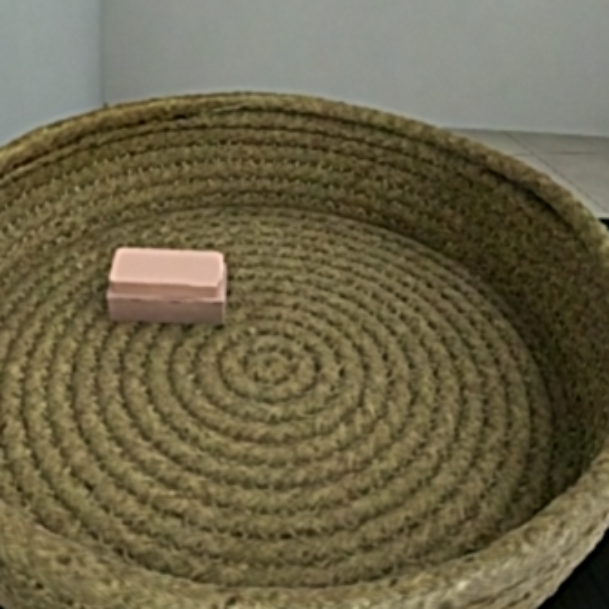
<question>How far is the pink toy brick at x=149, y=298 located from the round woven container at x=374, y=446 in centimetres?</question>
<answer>8.2 cm</answer>
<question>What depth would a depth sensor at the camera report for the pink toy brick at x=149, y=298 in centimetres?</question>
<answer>19.2 cm</answer>
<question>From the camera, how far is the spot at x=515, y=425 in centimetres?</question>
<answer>17.6 cm</answer>
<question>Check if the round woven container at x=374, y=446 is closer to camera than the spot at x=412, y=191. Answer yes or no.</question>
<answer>Yes</answer>
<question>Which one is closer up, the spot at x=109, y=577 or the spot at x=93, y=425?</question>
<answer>The spot at x=109, y=577</answer>
